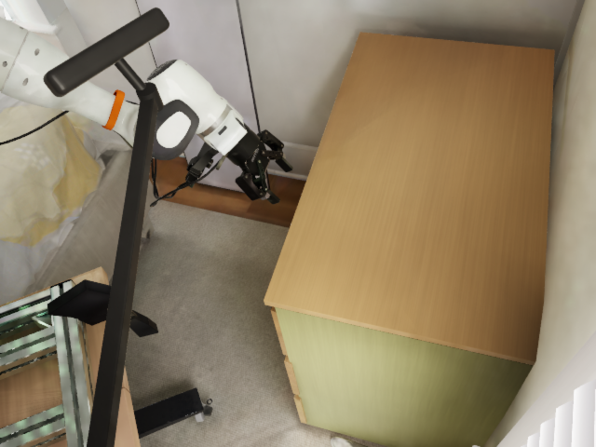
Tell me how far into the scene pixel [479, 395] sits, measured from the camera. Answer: 1039 mm
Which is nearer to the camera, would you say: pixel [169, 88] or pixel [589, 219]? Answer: pixel [589, 219]
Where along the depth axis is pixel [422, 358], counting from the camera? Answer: 982 mm
